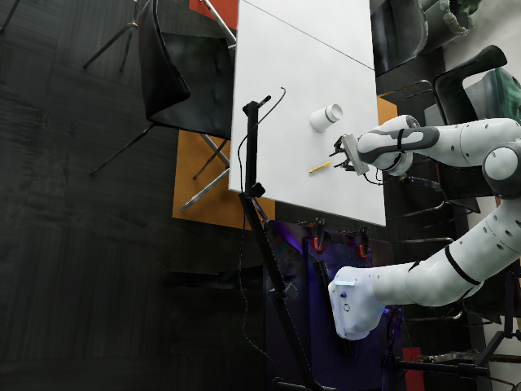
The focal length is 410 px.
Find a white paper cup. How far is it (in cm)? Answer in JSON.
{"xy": [325, 117], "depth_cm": 155.2}
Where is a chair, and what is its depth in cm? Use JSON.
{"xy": [468, 182], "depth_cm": 238.6}
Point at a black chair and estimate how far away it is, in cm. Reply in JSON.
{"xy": [171, 90], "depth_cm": 128.9}
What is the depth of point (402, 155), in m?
1.205
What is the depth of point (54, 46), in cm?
183.6
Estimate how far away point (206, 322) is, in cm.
193.3
